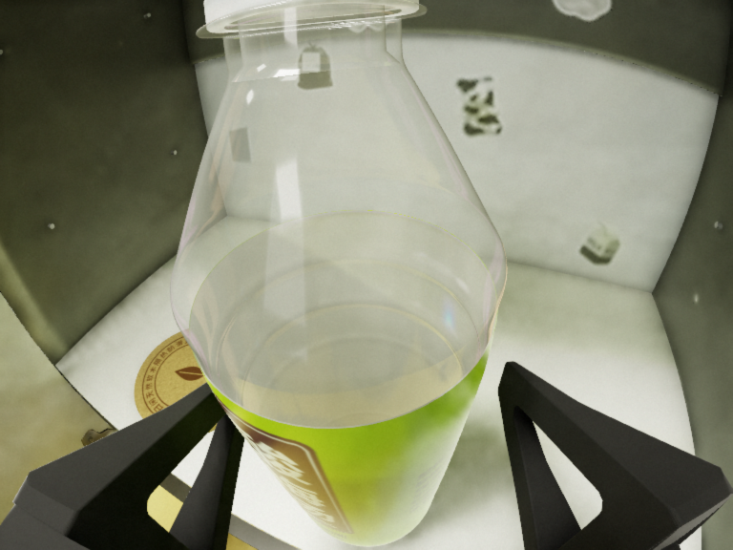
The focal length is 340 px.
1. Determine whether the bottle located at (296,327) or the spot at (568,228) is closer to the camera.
the bottle located at (296,327)
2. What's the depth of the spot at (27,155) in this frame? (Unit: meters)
approximately 0.169 m
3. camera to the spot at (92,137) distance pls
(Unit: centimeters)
approximately 22.6 cm
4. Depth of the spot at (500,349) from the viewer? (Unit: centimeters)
approximately 23.4 cm
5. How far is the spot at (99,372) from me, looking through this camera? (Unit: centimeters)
approximately 22.1 cm
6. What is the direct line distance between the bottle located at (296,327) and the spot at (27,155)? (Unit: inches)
approximately 12.4 in
